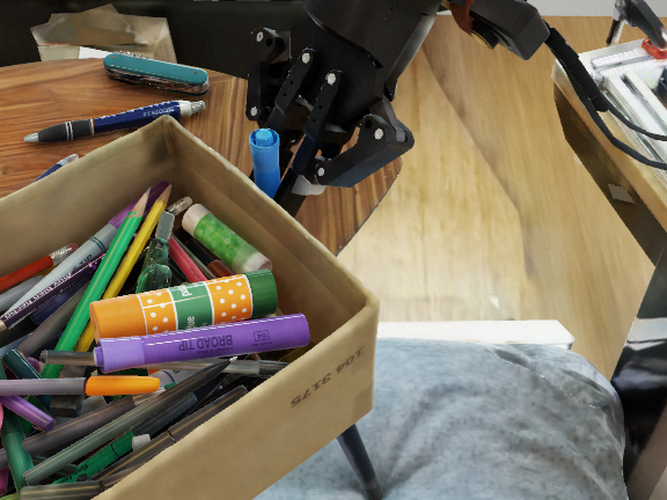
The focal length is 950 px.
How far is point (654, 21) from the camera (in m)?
1.115
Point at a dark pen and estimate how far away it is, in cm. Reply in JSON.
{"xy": [130, 420], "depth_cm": 50.1}
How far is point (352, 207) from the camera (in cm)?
70.0
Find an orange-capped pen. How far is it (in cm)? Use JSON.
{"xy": [9, 385], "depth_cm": 50.0}
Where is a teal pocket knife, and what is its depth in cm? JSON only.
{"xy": [130, 74], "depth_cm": 77.7}
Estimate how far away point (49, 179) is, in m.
0.566
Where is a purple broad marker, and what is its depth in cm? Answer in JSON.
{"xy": [298, 328], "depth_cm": 54.0}
